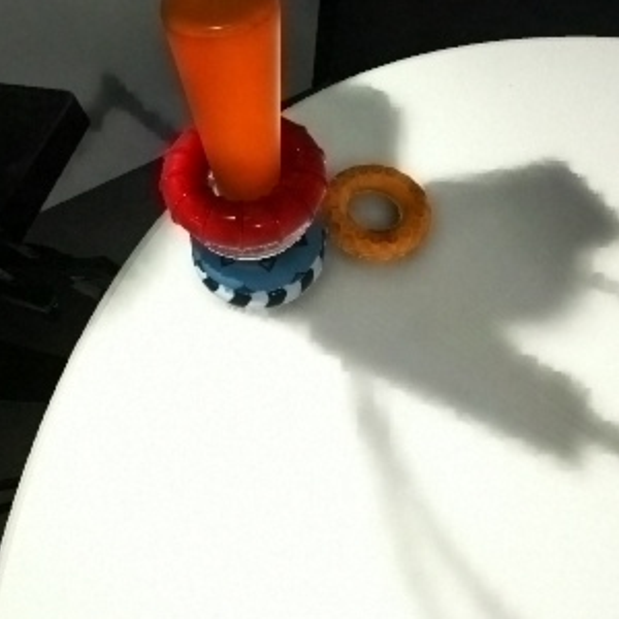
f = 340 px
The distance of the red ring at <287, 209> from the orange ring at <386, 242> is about 0.118 m.
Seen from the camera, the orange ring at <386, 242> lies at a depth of 0.259 m.
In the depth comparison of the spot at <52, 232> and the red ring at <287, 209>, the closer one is the red ring at <287, 209>.
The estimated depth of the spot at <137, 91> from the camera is 1.130 m.
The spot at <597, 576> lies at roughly 0.243 m from the camera.
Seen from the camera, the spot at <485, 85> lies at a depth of 0.341 m.
